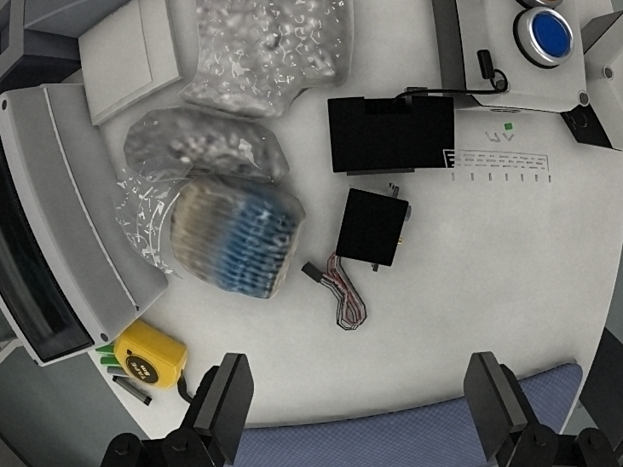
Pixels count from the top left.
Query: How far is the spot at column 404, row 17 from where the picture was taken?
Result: 16.2 centimetres
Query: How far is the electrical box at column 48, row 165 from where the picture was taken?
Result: 14.7 centimetres
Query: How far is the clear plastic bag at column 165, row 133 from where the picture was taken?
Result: 18.3 centimetres
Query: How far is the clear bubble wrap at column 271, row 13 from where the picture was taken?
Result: 14.7 centimetres
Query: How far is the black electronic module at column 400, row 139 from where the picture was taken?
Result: 16.0 centimetres
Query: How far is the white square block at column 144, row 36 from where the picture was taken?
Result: 16.9 centimetres
